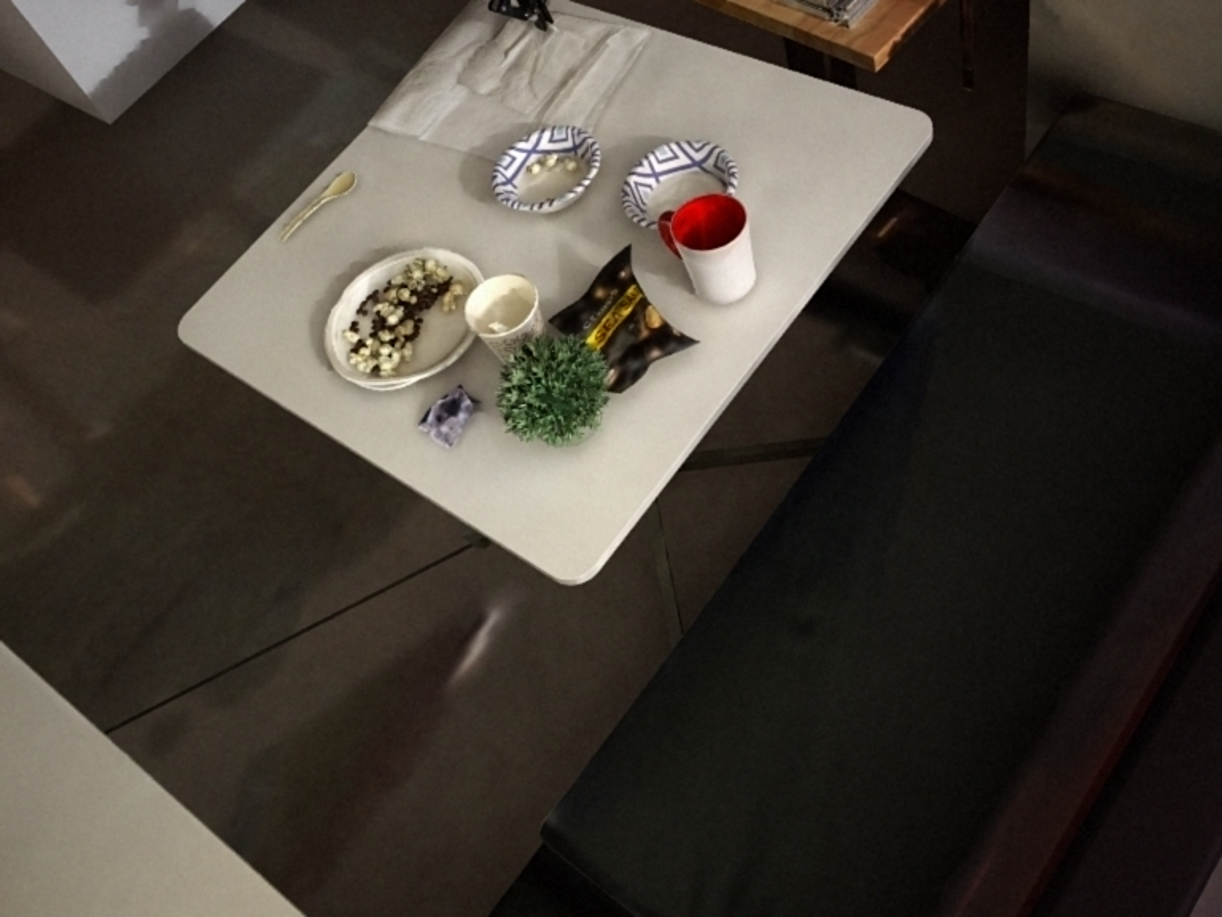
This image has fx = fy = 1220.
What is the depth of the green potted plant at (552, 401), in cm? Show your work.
Actual span ~ 12.5 cm
Endpoints: (549, 335), (555, 447)
Apparent span = sqrt((555 - 549)**2 + (447 - 335)**2) = 112 px
Distance = focal length * actual span / apparent span = 1220 * 12.5 / 112 = 136.2 cm
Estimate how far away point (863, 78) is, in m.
2.638
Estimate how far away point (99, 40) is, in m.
3.145
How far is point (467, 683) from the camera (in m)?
2.129
